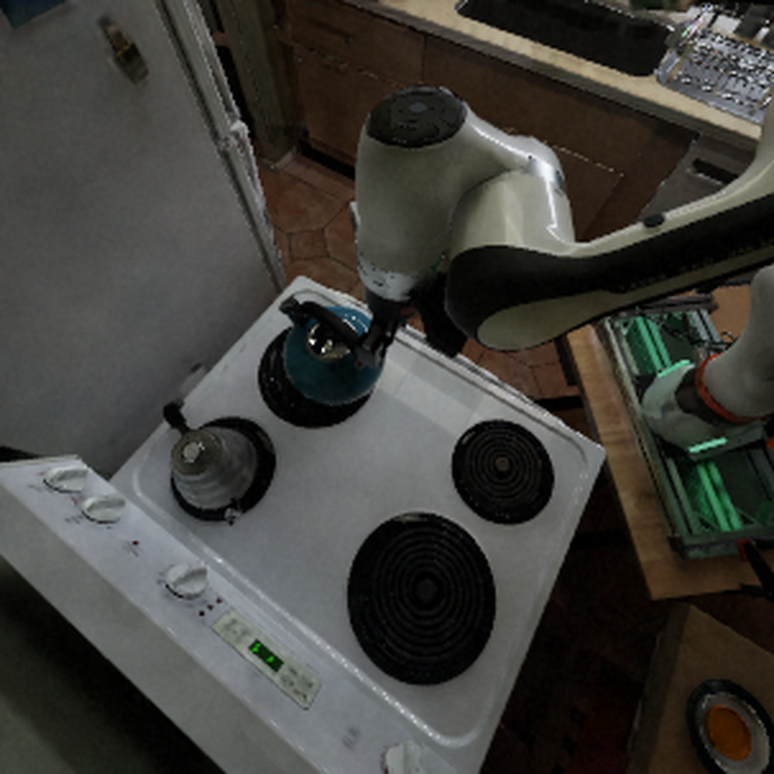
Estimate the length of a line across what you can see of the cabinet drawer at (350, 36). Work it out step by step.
Physical size ~ 22.0 cm
Edges: (341, 61), (361, 8)
Size in pixels = sqrt((361 - 341)**2 + (61 - 8)**2) = 57 px
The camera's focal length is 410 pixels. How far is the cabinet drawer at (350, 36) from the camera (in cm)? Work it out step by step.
Distance from the camera = focal length * physical size / size in pixels = 410 * 22.0 / 57 = 158.2 cm
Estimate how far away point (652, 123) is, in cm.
129.2
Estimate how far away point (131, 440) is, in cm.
107.9
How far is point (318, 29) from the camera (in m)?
1.70
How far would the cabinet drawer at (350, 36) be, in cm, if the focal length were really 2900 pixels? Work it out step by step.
Distance from the camera = focal length * physical size / size in pixels = 2900 * 22.0 / 57 = 1119.3 cm
